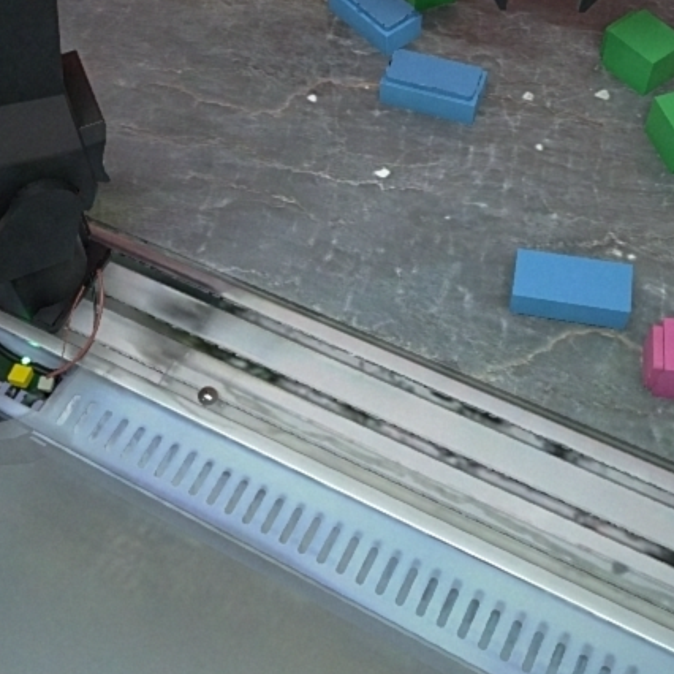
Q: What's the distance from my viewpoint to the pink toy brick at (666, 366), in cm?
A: 57.3 cm.
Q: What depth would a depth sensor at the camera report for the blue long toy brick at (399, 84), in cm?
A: 69.1 cm.
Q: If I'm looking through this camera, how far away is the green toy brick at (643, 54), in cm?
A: 68.2 cm.
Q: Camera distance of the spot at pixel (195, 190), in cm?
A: 67.6 cm.
